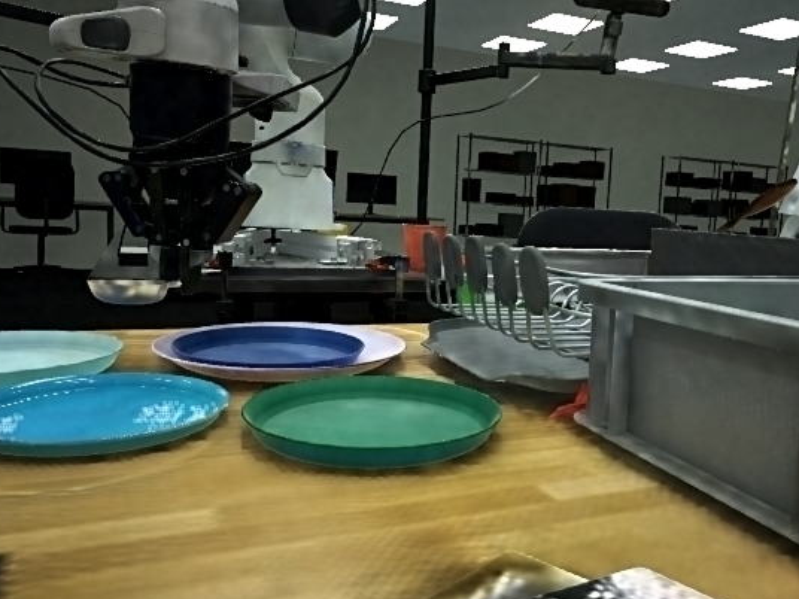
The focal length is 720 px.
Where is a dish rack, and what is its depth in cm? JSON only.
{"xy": [528, 359], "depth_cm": 70.9}
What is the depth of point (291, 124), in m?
1.150
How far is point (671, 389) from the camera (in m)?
0.477
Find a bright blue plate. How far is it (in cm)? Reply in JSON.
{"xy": [185, 409], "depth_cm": 55.3}
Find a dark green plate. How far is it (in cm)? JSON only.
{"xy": [385, 406], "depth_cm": 58.8}
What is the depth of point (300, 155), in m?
1.162
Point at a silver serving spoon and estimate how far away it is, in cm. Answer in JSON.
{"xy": [112, 291], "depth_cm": 51.6}
